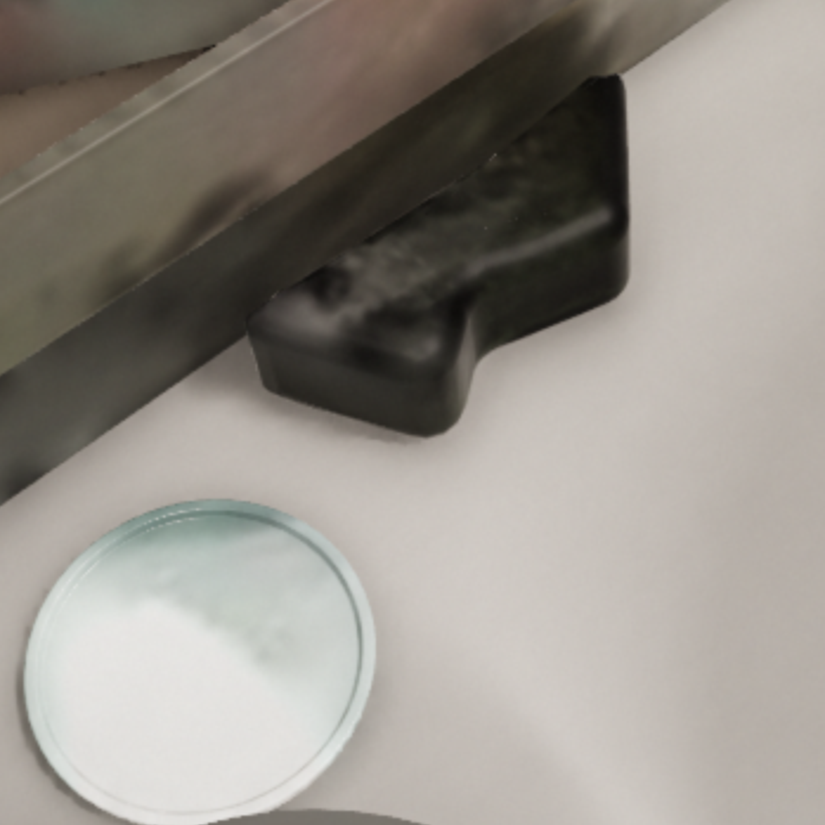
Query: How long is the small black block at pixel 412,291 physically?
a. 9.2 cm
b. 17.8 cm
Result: a
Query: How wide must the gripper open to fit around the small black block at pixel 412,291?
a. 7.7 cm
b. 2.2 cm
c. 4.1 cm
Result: c
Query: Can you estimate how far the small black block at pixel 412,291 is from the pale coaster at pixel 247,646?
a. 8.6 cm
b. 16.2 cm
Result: a
